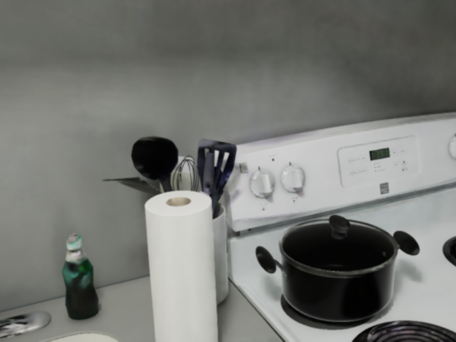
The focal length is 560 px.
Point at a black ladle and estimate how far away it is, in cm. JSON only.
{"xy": [151, 161], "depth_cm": 102.4}
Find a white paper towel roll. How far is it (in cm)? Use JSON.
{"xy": [181, 266], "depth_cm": 84.4}
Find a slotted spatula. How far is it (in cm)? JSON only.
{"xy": [207, 176], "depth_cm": 107.5}
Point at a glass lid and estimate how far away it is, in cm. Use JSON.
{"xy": [371, 248], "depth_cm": 105.3}
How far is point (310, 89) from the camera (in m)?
1.27
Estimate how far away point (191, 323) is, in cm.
88.0
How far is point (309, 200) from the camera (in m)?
1.21
